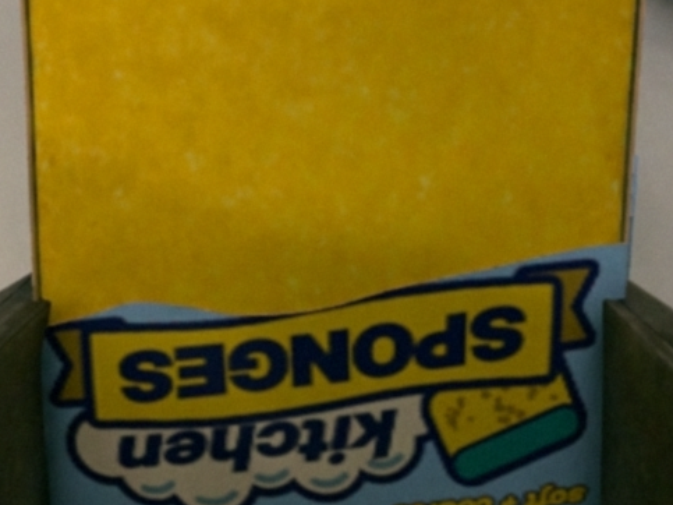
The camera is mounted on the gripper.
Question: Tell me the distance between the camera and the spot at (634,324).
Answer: 11.2 cm.

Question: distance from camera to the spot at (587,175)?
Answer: 11.7 cm.

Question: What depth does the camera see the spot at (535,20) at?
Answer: 11.2 cm.

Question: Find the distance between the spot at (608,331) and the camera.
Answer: 12.0 cm.

